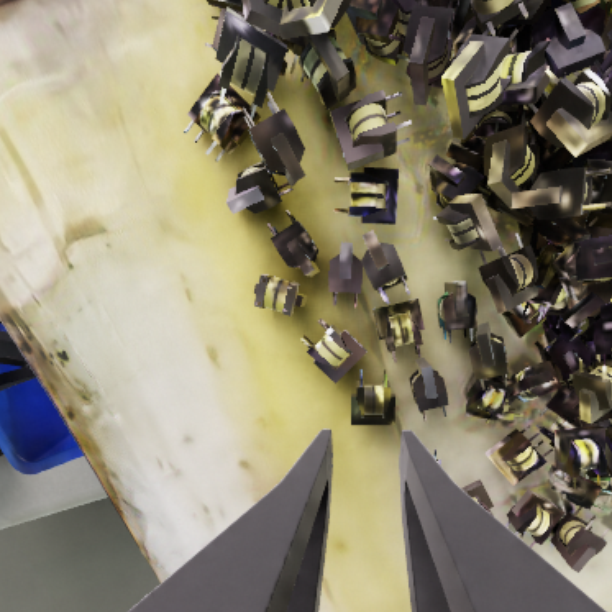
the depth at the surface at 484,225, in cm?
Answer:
Approximately 10 centimetres
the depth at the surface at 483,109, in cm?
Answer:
Approximately 9 centimetres
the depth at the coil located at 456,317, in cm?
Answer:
Approximately 11 centimetres
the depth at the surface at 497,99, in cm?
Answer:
Approximately 9 centimetres
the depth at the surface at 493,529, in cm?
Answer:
Approximately 5 centimetres
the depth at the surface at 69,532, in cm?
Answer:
Approximately 100 centimetres
